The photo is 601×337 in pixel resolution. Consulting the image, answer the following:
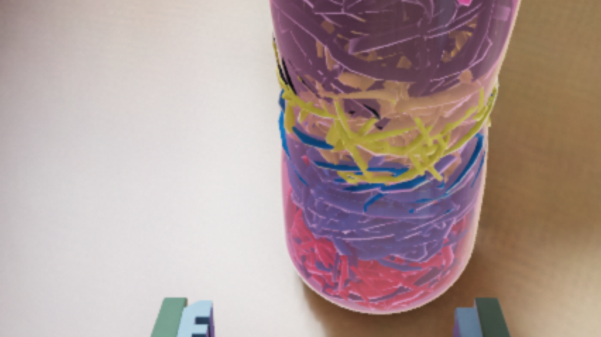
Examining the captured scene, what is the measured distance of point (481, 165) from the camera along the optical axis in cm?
15.1

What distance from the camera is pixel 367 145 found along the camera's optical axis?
135mm

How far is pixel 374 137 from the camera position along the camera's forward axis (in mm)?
133

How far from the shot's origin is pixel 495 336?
0.437ft

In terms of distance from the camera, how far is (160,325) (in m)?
0.14

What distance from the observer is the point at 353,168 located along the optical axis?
140 mm

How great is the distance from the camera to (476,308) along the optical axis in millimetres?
140

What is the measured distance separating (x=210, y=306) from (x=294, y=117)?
0.03 meters

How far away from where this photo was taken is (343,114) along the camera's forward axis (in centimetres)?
13.2

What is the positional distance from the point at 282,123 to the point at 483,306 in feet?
0.14

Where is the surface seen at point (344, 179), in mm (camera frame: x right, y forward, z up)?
(7, 142, -2)

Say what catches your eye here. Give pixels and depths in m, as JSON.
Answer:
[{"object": "yellow rubber bands", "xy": [343, 136], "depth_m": 0.135}, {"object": "blue rubber bands", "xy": [402, 185], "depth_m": 0.141}]

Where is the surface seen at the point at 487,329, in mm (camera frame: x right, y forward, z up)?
(27, 135, -23)
